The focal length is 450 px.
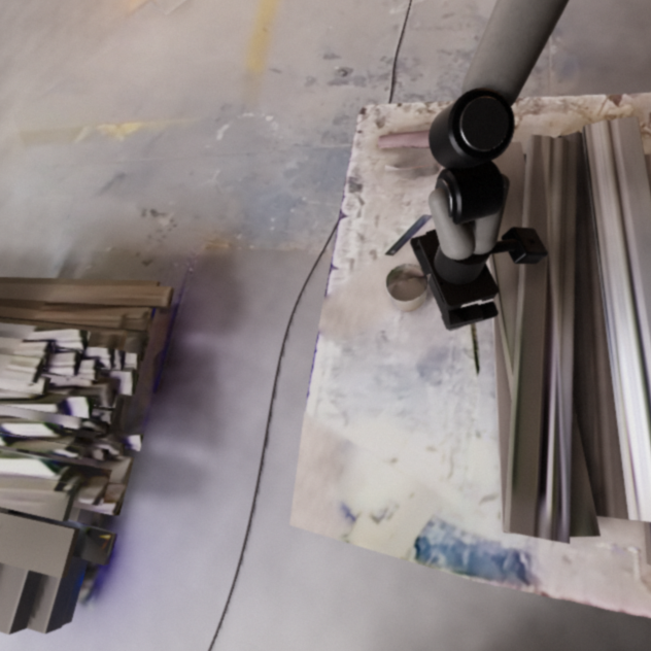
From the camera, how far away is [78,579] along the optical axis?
1479mm

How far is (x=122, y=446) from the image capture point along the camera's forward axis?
138.8 cm

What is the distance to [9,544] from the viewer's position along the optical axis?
1.337 meters

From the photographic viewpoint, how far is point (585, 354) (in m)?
0.634

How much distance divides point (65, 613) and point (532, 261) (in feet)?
5.555

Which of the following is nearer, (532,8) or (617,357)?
(532,8)

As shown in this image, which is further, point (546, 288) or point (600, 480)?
point (546, 288)

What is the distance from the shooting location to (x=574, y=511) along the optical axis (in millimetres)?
565

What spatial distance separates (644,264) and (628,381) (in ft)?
0.560

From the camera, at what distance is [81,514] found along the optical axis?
1.459m

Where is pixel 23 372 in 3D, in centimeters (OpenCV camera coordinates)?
(-89.4, 13.8, 133.7)

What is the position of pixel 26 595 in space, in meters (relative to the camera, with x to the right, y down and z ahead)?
(-0.900, 0.812, 1.361)

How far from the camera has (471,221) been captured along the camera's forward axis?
19.10 inches

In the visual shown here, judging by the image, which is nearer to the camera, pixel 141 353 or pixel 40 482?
pixel 40 482

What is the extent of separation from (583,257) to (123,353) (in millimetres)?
1254

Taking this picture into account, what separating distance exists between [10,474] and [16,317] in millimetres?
615

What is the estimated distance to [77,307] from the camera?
1.652m
